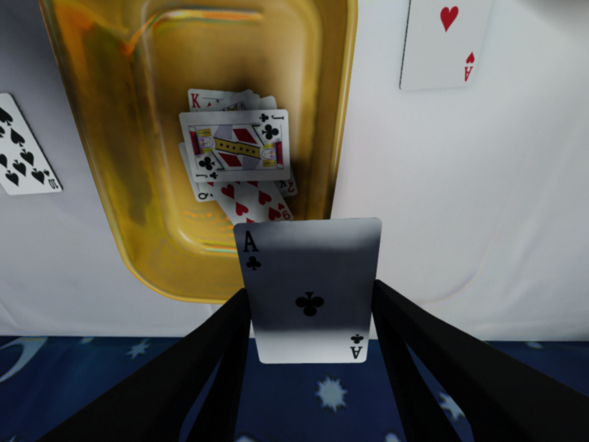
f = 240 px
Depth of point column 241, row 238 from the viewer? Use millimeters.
94 mm, roughly.

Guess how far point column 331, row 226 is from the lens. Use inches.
3.6 in or so.

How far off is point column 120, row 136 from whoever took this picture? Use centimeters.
Maybe 17.7 cm.

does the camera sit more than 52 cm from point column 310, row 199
no

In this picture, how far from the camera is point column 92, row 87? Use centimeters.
Roughly 15.2 cm from the viewpoint.

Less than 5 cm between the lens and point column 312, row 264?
no

